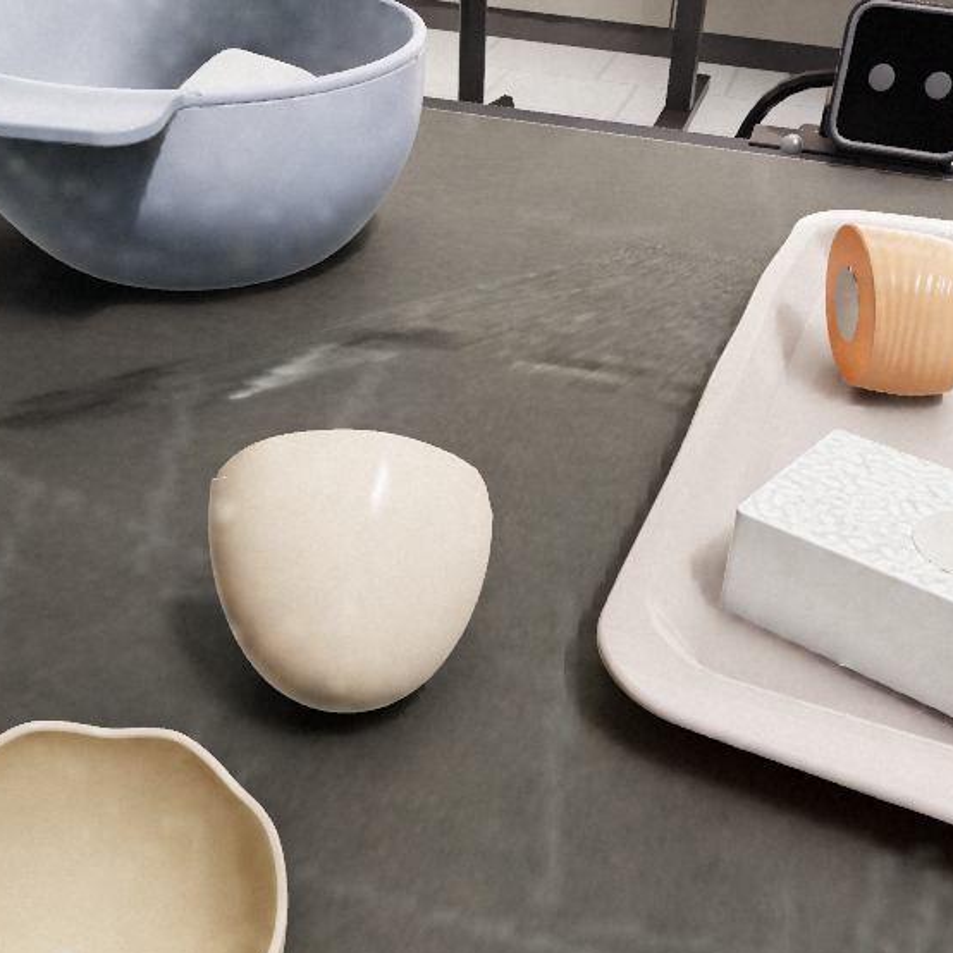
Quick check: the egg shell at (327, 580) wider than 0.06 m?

no

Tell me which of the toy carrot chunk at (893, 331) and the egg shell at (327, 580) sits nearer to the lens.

egg shell

